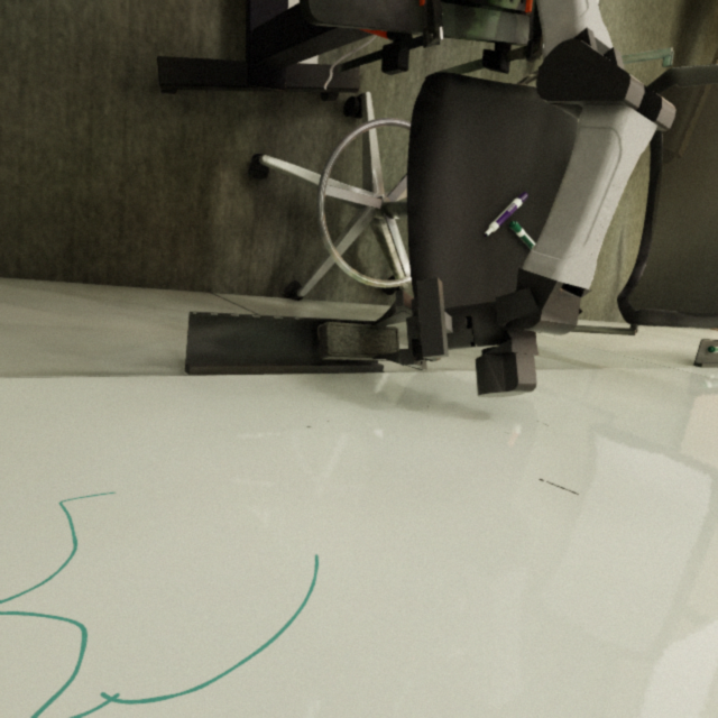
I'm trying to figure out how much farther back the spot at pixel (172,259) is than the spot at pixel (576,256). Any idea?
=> Approx. 928 millimeters.
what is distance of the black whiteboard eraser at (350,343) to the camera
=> Approx. 739 millimeters.
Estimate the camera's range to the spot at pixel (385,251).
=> Approx. 1727 millimeters.
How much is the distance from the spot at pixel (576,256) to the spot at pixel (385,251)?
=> Approx. 1205 millimeters.
